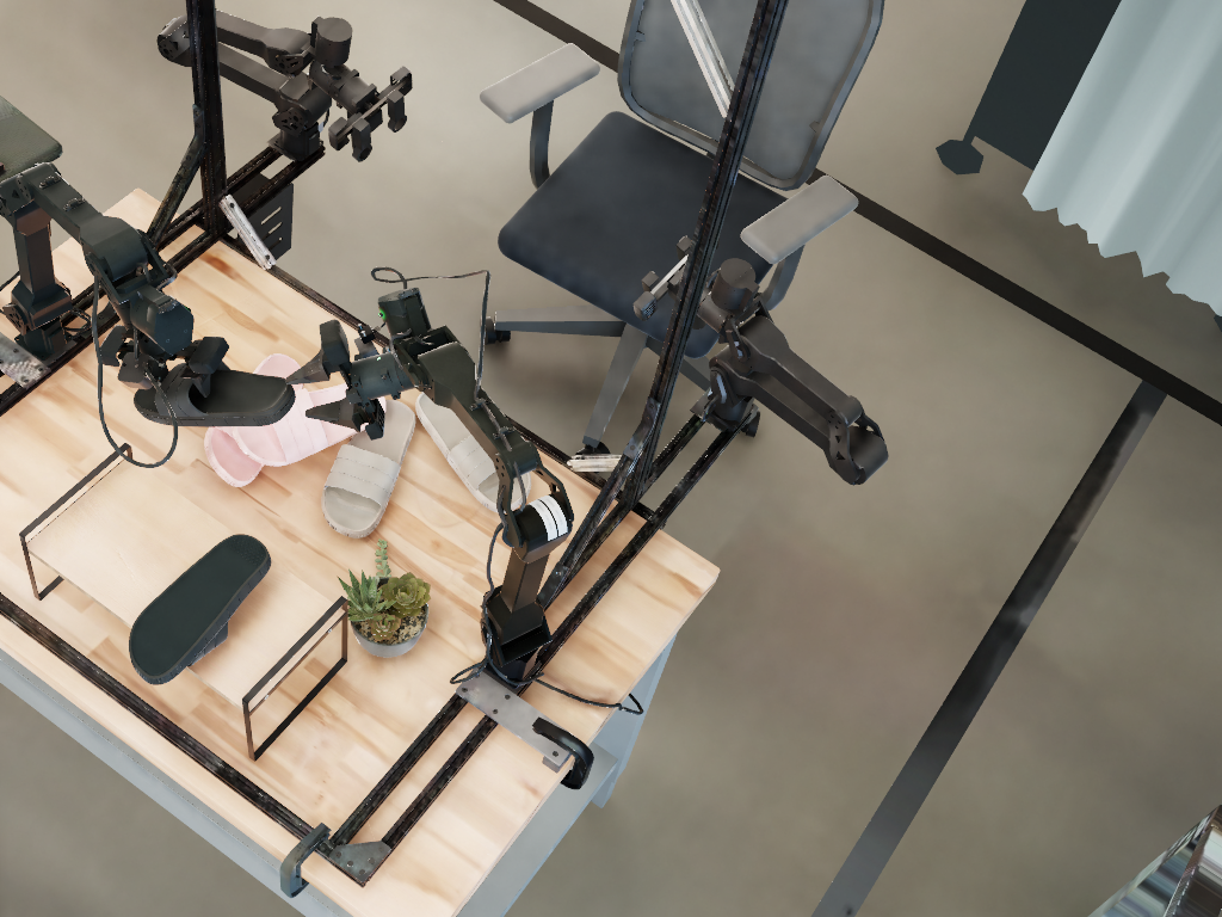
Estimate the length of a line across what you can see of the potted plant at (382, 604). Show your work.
Real span ≈ 11.7 cm
Endpoints: (379, 656), (384, 576)
Span in the image = sqrt((384 - 379)^2 + (656 - 576)^2) = 80 px
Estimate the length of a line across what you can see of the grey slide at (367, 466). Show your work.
Real span ≈ 9.8 cm
Endpoints: (337, 454), (397, 478)
Span in the image = sqrt((397 - 337)^2 + (478 - 454)^2) = 65 px
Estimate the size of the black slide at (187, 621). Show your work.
Real span ≈ 23.4 cm
Endpoints: (134, 670), (267, 549)
Span in the image = sqrt((267 - 134)^2 + (670 - 549)^2) = 180 px
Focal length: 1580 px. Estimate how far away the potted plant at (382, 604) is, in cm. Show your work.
Depth = focal length * real span / span in the image = 1580 * 11.7 / 80 = 231.1 cm
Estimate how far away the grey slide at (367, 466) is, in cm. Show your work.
Depth = focal length * real span / span in the image = 1580 * 9.8 / 65 = 238.2 cm
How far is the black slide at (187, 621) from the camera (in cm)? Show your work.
Depth = focal length * real span / span in the image = 1580 * 23.4 / 180 = 205.4 cm
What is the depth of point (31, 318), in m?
2.368
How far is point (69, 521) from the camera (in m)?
2.192
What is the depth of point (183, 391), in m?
2.163
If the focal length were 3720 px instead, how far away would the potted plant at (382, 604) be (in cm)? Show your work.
Depth = focal length * real span / span in the image = 3720 * 11.7 / 80 = 544.0 cm
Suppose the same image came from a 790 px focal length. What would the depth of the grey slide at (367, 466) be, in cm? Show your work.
Depth = focal length * real span / span in the image = 790 * 9.8 / 65 = 119.1 cm
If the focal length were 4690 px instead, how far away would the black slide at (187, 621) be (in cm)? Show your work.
Depth = focal length * real span / span in the image = 4690 * 23.4 / 180 = 609.7 cm
